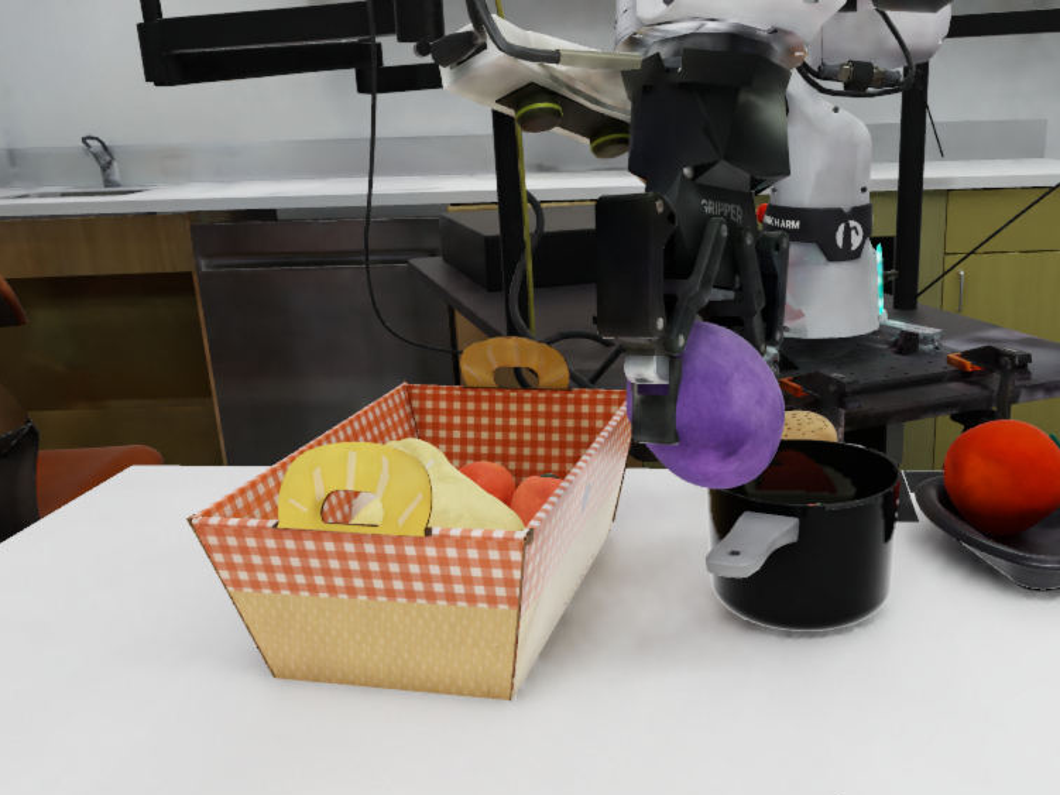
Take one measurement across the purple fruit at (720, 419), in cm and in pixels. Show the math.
True span ~ 6.9 cm
Edge pixels: (697, 485), (748, 341)
Apparent span = sqrt((748 - 697)**2 + (485 - 341)**2) = 153 px
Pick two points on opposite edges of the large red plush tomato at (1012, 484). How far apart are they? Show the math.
True span ~ 7.4 cm
Edge pixels: (982, 423), (1033, 525)
Apparent span = sqrt((1033 - 982)**2 + (525 - 423)**2) = 114 px
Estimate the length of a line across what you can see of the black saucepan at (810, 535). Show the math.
True span ~ 10.6 cm
Edge pixels: (708, 535), (895, 535)
Apparent span = 895 - 708 = 187 px
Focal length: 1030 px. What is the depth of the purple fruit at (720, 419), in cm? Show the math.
Distance = focal length * true span / apparent span = 1030 * 6.9 / 153 = 46.5 cm
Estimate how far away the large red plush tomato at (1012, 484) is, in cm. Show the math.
Distance = focal length * true span / apparent span = 1030 * 7.4 / 114 = 66.9 cm
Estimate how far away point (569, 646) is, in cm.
58.2
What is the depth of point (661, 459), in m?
0.470
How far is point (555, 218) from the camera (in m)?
1.823
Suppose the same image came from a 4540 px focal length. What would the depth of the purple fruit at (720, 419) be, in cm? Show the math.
Distance = focal length * true span / apparent span = 4540 * 6.9 / 153 = 204.7 cm
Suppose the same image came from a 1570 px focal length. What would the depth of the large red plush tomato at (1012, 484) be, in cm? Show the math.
Distance = focal length * true span / apparent span = 1570 * 7.4 / 114 = 101.9 cm
